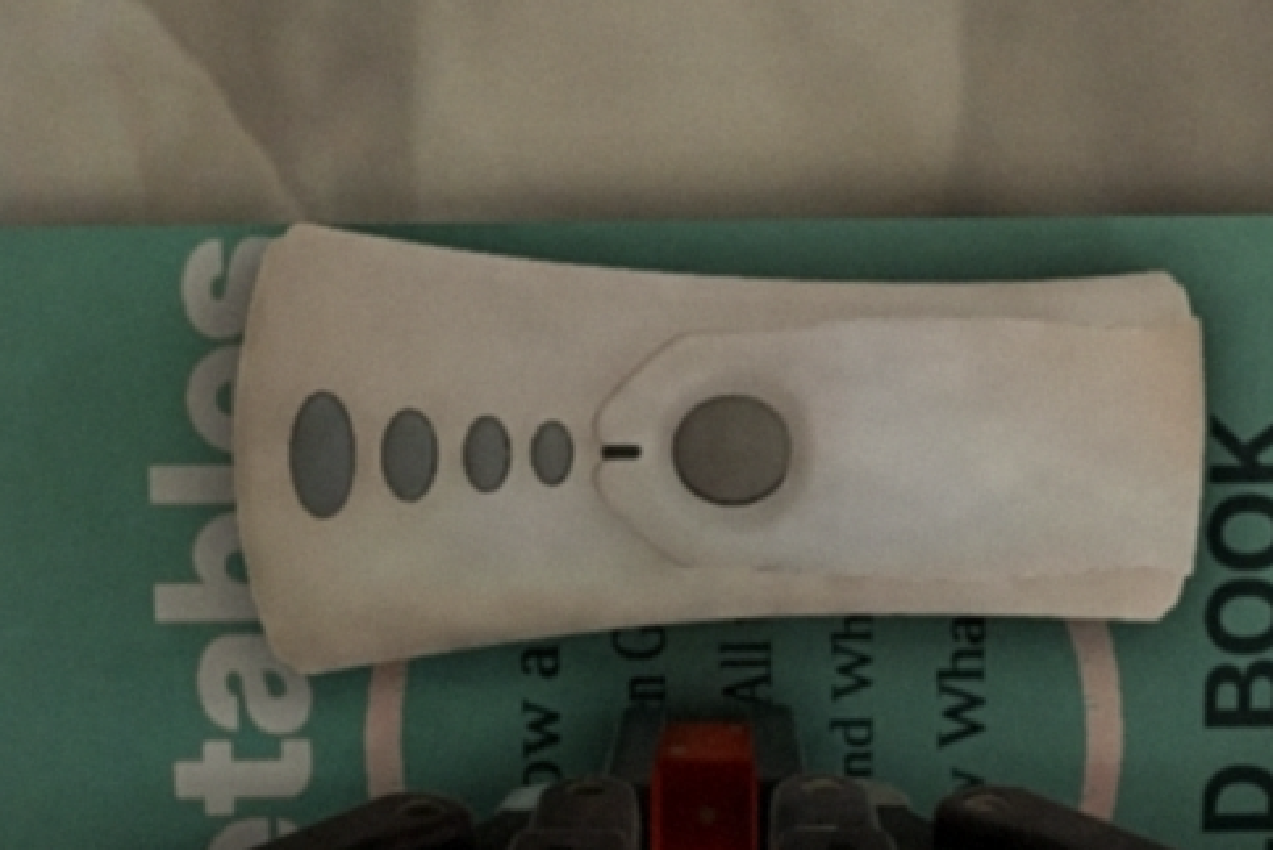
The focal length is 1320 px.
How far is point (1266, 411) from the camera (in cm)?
20.1
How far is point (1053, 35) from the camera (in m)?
0.217
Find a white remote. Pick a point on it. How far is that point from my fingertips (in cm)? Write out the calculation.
Where the fingertips would meet: at (708, 770), depth ≈ 20.2 cm
White remote: at (771, 480), depth ≈ 16.7 cm
Ahead = object depth - fingertip depth = 16.7 - 20.2 = -3.5 cm
Right of the fingertips ≈ 0.8 cm
Down from the fingertips ≈ -4.4 cm
Distance = √(ahead² + right² + down²) = √((-3.5)² + 0.8² + (-4.4)²) = 5.7 cm
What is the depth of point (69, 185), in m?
0.223
